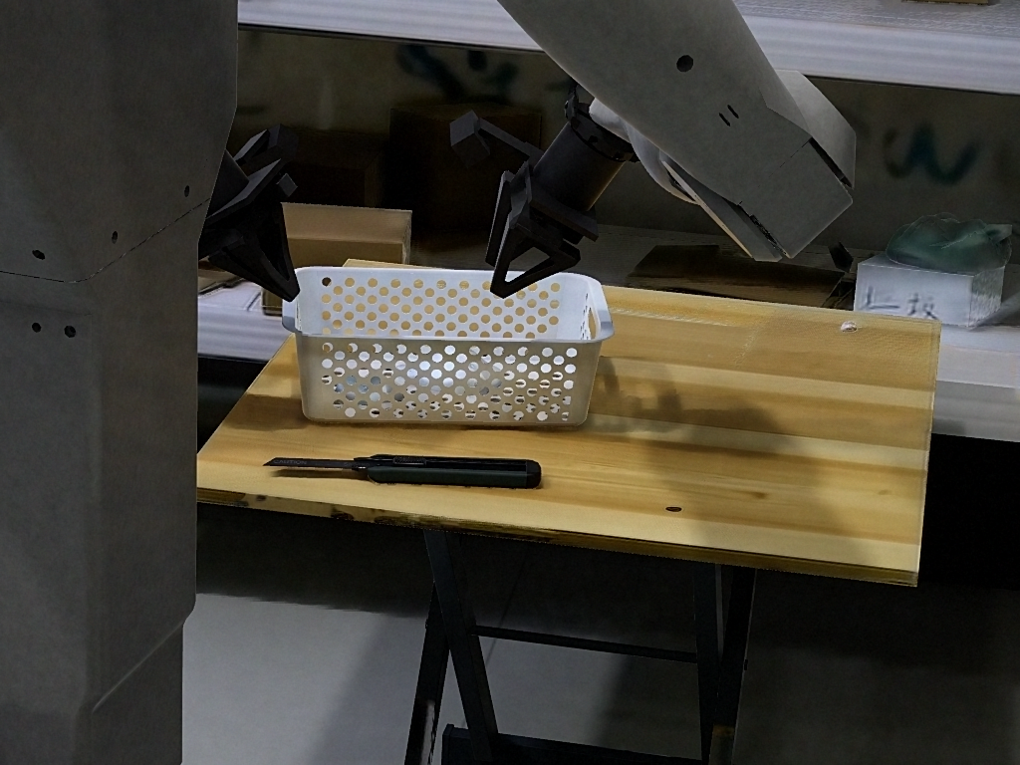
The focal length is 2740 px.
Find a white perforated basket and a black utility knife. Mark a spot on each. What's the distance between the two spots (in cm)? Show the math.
White perforated basket: at (576, 348), depth ≈ 232.6 cm
Black utility knife: at (525, 472), depth ≈ 223.9 cm
Gap across the image ≈ 11.2 cm
Depth gap = 232.6 − 223.9 = 8.7 cm
Straight-line distance = √(gap across the image² + depth gap²) = √(11.2² + 8.7²) = 14.2 cm
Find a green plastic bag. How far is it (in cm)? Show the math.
Position in the image: (948, 246)
Edges: (892, 236), (1010, 248)
Apparent size = √((1010 − 892)² + (248 − 236)²) = 119 px
Real size ≈ 12.6 cm
Distance = focal length × real size ÷ apparent size = 2740 × 12.6 ÷ 119 = 290.1 cm
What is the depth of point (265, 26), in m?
2.751
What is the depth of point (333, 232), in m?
2.859
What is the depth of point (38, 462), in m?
1.701
